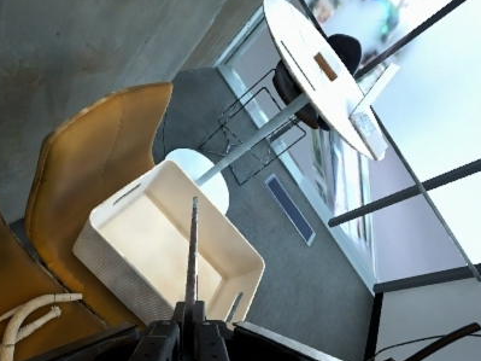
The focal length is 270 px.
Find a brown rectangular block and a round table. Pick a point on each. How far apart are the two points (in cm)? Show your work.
Brown rectangular block: pixel (333, 71), depth: about 118.6 cm
Round table: pixel (338, 102), depth: about 114.7 cm
Difference across the image: about 14.7 cm
Depth difference = 118.6 - 114.7 = 3.9 cm
Total distance = sqrt(difference across the image^2 + depth difference^2) = sqrt(14.7^2 + 3.9^2) = 15.2 cm
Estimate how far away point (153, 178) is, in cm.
72.1
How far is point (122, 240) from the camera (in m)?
0.67
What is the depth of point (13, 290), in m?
0.51
